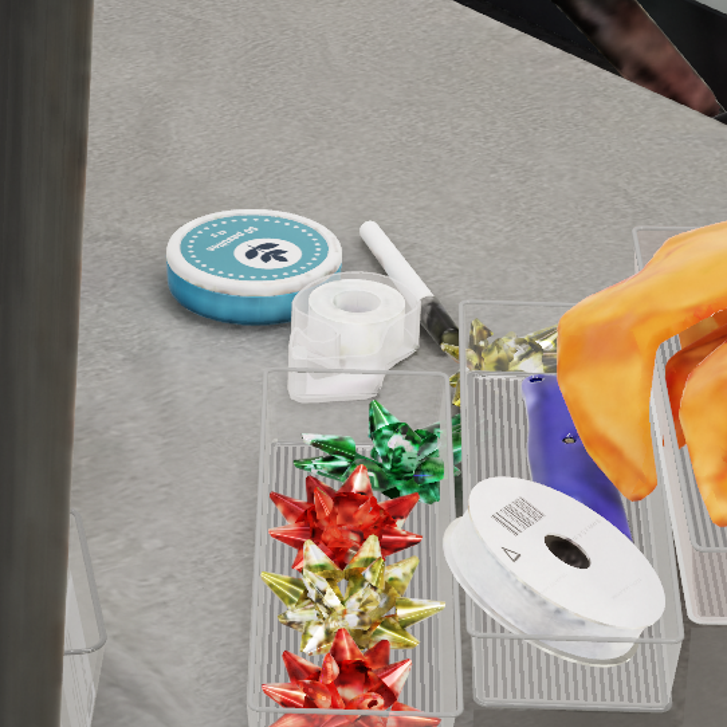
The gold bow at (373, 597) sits 4.8 ft from the camera.
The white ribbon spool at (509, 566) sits 4.5 ft from the camera.
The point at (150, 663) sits 4.8 ft from the camera.
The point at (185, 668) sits 4.8 ft from the camera.
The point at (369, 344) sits 5.5 ft from the camera.
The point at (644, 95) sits 6.4 ft from the camera.
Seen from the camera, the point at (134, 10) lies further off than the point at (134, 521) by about 1.5 ft.
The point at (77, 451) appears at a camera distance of 5.3 ft.
